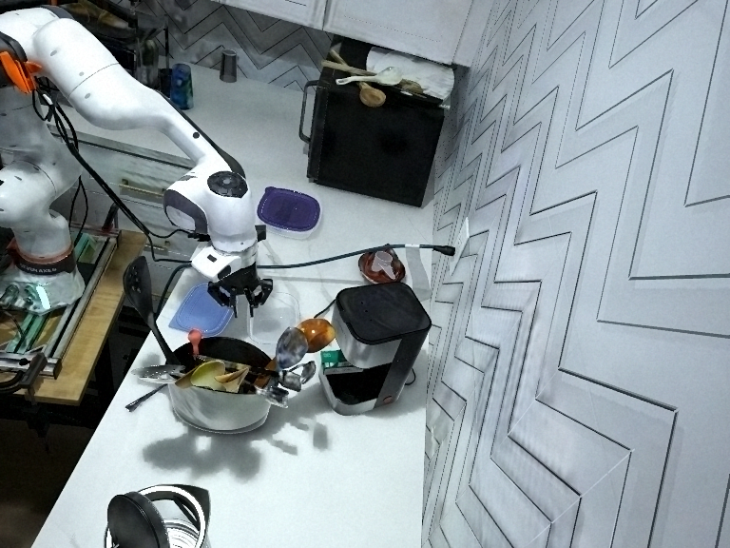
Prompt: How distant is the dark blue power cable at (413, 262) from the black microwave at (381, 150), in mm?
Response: Around 466 millimeters.

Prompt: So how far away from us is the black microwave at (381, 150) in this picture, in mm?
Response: That's 1615 millimeters.

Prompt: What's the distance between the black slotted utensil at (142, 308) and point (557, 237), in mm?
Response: About 696 millimeters.

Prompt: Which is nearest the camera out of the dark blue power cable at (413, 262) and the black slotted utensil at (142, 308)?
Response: That would be the black slotted utensil.

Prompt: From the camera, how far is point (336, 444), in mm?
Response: Approximately 1095 millimeters.

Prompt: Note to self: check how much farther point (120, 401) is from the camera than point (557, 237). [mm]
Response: by 352 millimeters

